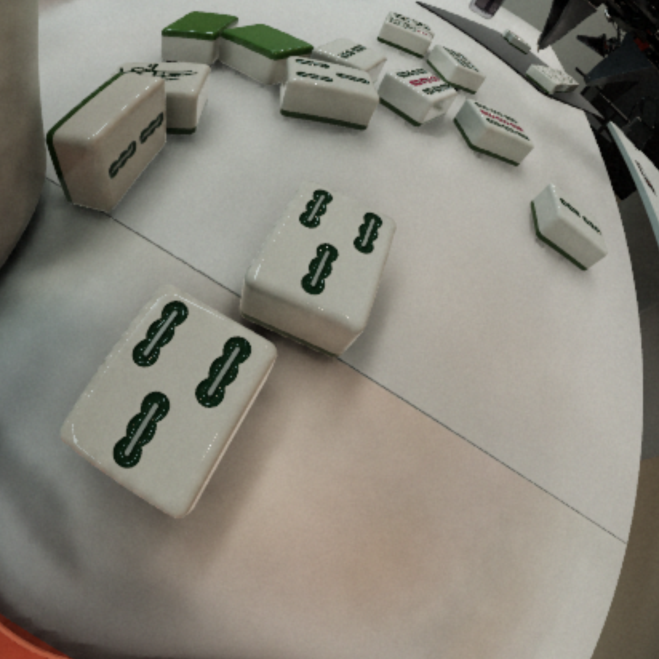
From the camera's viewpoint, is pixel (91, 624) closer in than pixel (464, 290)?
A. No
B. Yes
B.
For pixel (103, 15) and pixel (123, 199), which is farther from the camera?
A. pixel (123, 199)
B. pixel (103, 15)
B.
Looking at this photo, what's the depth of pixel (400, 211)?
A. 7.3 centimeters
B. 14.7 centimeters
B.
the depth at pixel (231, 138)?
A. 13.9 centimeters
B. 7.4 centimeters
A.
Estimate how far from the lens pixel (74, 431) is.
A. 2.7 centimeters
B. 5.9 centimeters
B.
